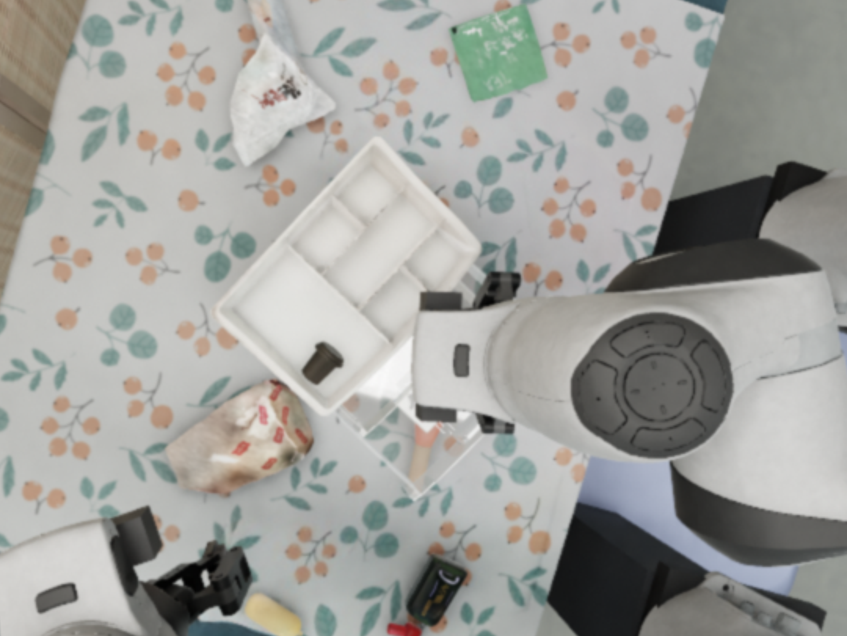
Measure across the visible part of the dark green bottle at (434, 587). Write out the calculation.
Real size ≈ 7.7 cm
Edge pixels: (416, 618), (451, 560)
Size in pixels = √((451 − 416)² + (618 − 560)²) = 68 px
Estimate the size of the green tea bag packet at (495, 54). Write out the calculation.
Real size ≈ 9.6 cm
Edge pixels: (461, 66), (538, 41)
Size in pixels = √((538 − 461)² + (66 − 41)²) = 81 px
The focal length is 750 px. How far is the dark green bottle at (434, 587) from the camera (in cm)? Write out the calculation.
Depth = focal length × real size / size in pixels = 750 × 7.7 / 68 = 84.9 cm
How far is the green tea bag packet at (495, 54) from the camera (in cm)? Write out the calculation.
Depth = focal length × real size / size in pixels = 750 × 9.6 / 81 = 88.9 cm
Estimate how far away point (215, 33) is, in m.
0.863
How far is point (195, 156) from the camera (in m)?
0.865
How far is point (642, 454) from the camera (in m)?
0.353
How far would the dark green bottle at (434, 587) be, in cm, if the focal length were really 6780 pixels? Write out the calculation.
Depth = focal length × real size / size in pixels = 6780 × 7.7 / 68 = 767.7 cm
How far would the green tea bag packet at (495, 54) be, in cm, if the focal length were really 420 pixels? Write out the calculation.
Depth = focal length × real size / size in pixels = 420 × 9.6 / 81 = 49.8 cm
